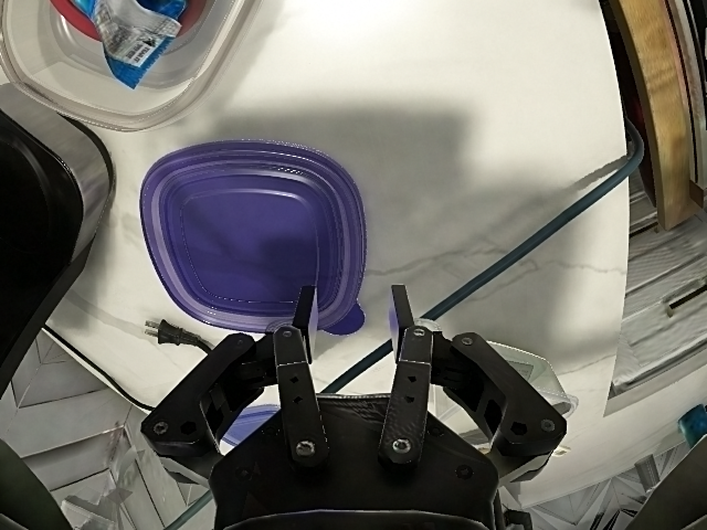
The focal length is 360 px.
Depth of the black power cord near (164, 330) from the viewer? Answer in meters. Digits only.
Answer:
0.305
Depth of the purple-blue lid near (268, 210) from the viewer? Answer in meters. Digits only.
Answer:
0.239
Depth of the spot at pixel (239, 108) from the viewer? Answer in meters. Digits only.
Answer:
0.197
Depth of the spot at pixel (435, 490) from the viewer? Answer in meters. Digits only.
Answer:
0.081
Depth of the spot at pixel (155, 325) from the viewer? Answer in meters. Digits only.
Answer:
0.308
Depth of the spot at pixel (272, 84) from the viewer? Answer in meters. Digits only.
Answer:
0.189
